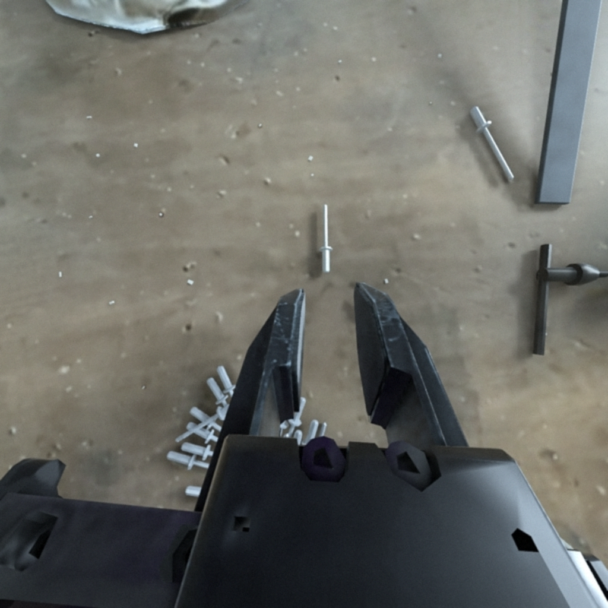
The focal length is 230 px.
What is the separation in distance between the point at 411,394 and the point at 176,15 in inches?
9.93

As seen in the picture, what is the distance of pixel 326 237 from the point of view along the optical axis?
0.440 ft

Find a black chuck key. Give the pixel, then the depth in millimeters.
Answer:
(576, 275), 122 millimeters

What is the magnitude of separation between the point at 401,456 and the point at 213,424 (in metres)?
0.124

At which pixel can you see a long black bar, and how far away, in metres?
(582,22), 0.120 metres

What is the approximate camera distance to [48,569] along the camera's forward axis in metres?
0.028

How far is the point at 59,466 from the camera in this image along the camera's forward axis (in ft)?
0.126

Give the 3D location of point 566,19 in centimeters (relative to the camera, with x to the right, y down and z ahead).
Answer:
(13.5, -14.7, 12.0)

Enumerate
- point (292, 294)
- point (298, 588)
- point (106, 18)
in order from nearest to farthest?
1. point (298, 588)
2. point (292, 294)
3. point (106, 18)

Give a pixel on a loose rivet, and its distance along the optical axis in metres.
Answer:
[475,116], 0.137 metres

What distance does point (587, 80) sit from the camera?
0.123m

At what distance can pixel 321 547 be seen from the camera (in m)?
0.021

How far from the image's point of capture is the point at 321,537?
0.070ft

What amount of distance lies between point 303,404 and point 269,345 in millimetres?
76

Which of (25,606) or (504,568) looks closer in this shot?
(504,568)

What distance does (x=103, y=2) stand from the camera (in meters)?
0.150

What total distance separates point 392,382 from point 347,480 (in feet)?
0.124

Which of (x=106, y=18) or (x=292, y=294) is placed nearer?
(x=292, y=294)

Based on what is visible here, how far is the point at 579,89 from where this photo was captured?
12.4cm

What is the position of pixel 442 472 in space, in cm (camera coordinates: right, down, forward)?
(1.5, 1.8, 2.5)
